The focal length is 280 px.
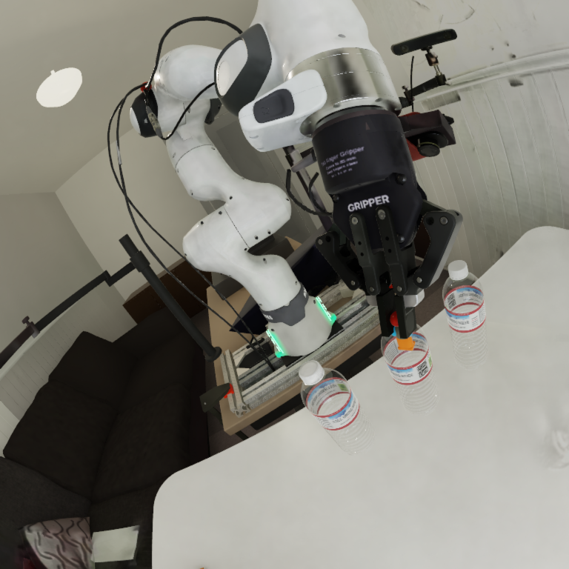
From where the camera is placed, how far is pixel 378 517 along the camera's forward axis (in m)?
0.27

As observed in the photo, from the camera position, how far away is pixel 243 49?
0.19 metres

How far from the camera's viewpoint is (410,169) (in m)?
0.18

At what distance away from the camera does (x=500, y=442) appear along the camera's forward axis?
262 mm

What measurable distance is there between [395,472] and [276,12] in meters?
0.55

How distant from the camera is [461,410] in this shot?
0.34 meters

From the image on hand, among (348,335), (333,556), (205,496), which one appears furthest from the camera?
(348,335)

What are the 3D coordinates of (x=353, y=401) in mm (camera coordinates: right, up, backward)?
(90, -151, -337)

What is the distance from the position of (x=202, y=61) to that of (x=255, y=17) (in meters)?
0.20

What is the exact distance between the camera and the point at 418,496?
0.27 m

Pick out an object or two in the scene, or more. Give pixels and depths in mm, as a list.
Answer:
- water bottle [355,424]: 340 mm

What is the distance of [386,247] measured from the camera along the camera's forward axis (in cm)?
19.8

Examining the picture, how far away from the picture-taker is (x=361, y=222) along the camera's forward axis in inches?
8.17

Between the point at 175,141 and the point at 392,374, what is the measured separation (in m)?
0.62

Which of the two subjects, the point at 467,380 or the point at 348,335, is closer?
the point at 467,380

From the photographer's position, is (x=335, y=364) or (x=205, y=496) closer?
(x=205, y=496)

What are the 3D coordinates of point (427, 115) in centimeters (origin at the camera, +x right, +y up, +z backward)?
(12.8, 15.2, -19.8)

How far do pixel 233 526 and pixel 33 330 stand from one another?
0.67 m
